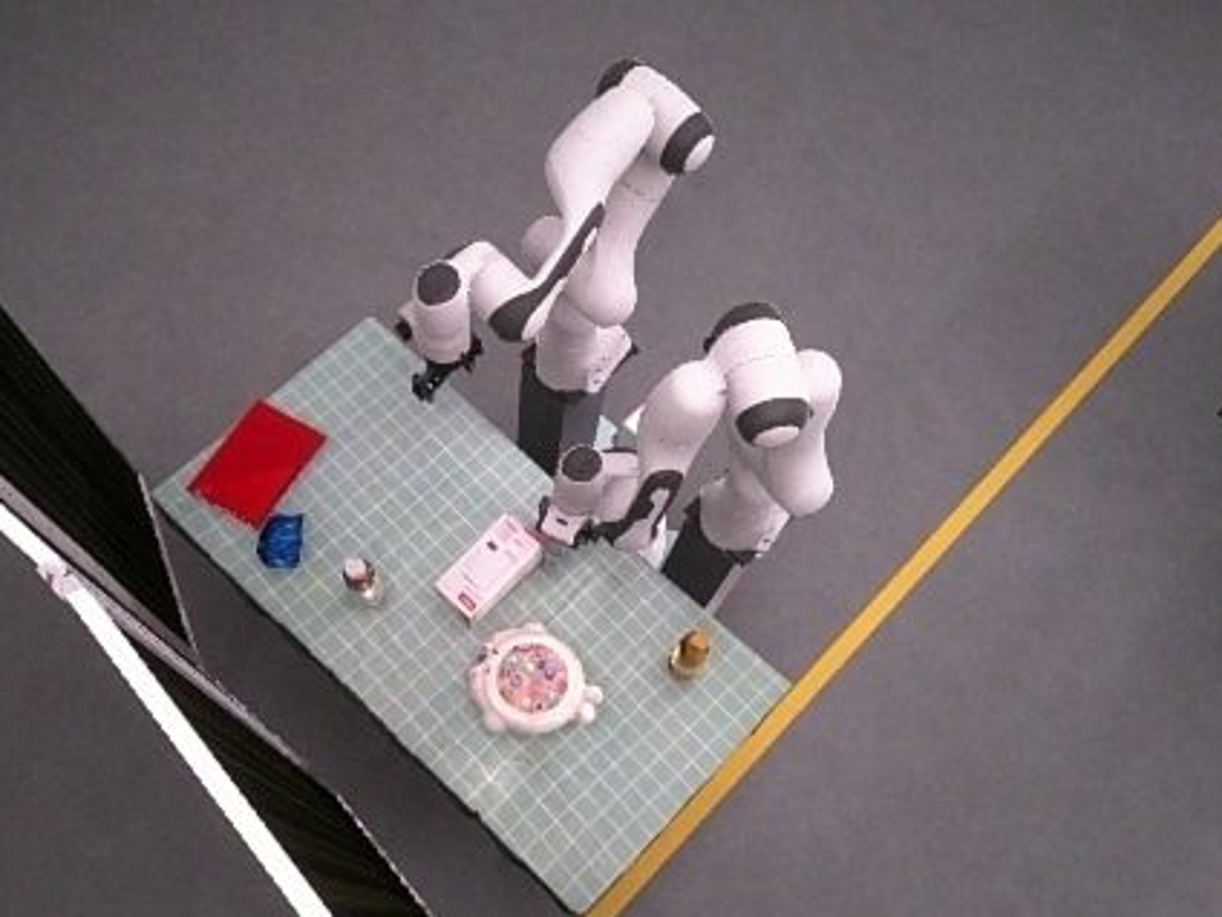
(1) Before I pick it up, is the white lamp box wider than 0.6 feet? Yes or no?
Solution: No
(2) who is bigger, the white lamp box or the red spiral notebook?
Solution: The red spiral notebook
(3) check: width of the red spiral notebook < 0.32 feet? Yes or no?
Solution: No
